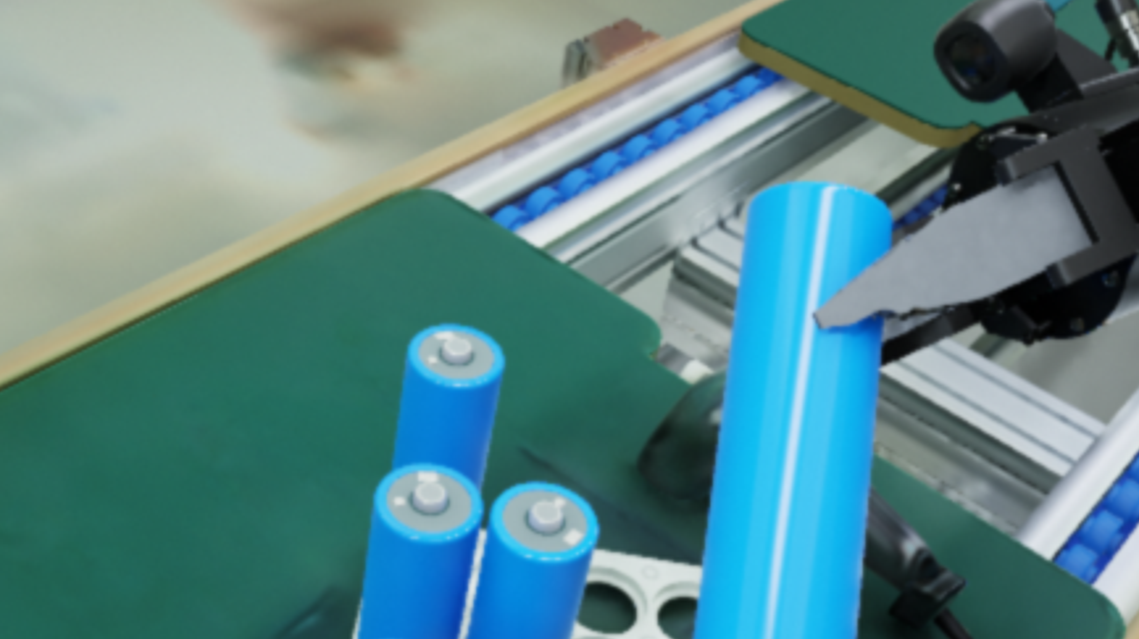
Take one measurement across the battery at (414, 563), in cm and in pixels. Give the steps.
True span ~ 3.8 cm
Edge pixels: (368, 555), (470, 574)
Apparent span = sqrt((470 - 368)**2 + (574 - 555)**2) = 104 px
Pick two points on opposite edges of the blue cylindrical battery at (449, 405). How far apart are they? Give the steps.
True span ~ 3.8 cm
Edge pixels: (402, 397), (494, 414)
Apparent span = sqrt((494 - 402)**2 + (414 - 397)**2) = 94 px
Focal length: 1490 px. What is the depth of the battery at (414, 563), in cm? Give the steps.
Distance = focal length * true span / apparent span = 1490 * 3.8 / 104 = 54.4 cm
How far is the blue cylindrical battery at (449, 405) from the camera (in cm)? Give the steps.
Distance = focal length * true span / apparent span = 1490 * 3.8 / 94 = 60.2 cm
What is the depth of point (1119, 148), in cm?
39.7
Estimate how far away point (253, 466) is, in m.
0.752
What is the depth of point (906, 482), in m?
0.808
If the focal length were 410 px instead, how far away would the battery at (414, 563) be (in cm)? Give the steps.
Distance = focal length * true span / apparent span = 410 * 3.8 / 104 = 15.0 cm
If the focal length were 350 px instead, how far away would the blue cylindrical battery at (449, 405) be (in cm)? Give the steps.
Distance = focal length * true span / apparent span = 350 * 3.8 / 94 = 14.1 cm
